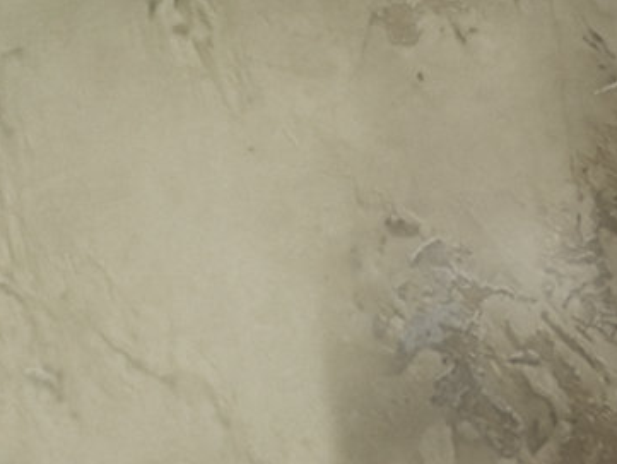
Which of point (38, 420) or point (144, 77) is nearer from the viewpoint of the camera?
point (38, 420)

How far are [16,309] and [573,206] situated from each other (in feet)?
0.593

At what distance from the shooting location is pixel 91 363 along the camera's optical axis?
18.1 centimetres

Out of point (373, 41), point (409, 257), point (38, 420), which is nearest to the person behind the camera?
point (38, 420)

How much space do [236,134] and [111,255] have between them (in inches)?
2.23

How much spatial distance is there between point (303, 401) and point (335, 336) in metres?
0.021

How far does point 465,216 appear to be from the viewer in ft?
0.674

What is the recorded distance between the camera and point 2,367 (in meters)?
0.179

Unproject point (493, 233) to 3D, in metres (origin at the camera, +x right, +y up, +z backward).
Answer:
(0.060, 0.000, -0.205)

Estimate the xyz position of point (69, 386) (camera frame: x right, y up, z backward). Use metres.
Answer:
(-0.069, -0.044, -0.179)

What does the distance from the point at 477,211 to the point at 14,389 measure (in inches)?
5.98

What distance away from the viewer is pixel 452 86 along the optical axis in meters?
0.220

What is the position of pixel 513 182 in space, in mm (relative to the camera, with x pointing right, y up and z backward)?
(69, 17, -211)

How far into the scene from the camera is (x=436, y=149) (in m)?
0.212

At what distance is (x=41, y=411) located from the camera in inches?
6.94

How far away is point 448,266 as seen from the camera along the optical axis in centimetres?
20.0

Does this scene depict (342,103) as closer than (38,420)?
No

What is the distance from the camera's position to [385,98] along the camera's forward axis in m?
0.216

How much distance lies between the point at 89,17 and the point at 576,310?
192mm

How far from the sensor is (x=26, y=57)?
0.208m

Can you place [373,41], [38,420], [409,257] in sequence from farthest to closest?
[373,41] → [409,257] → [38,420]

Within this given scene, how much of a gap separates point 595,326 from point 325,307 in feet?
0.281

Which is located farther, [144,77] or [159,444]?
[144,77]
